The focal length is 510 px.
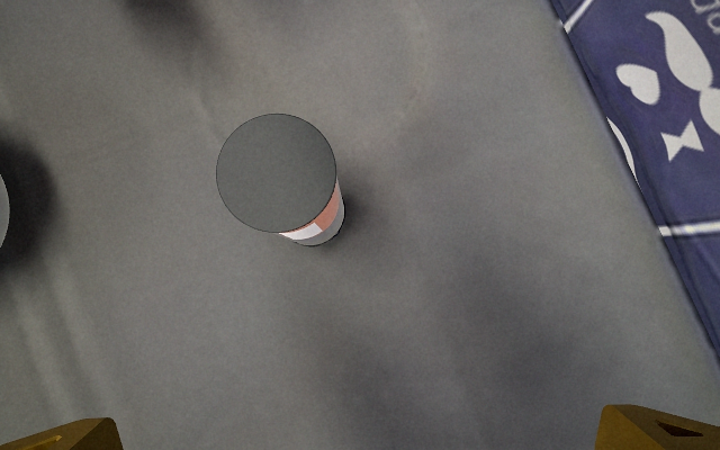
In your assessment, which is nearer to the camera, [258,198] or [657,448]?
[657,448]

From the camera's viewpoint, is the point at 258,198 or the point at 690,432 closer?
the point at 690,432

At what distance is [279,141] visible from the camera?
0.175 meters

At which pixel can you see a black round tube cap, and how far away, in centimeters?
(252, 174), 17.4 centimeters

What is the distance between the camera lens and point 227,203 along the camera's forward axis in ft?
0.570

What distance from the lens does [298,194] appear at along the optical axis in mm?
174

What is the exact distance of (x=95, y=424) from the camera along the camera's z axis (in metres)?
0.085

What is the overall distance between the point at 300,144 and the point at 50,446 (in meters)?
0.118

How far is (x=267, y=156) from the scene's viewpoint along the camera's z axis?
17.5cm

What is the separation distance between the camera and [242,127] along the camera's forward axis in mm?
176

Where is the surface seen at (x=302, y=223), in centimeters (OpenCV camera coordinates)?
(-2.0, -0.1, 17.3)

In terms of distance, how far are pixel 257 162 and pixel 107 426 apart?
0.104m

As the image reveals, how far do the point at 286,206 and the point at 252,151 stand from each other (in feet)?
0.074

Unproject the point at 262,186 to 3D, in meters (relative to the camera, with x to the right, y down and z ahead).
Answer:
(-0.034, -0.013, 0.174)

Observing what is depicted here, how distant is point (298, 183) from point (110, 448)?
103 mm

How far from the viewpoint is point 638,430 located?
0.079m

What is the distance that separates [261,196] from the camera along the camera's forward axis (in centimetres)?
17.4
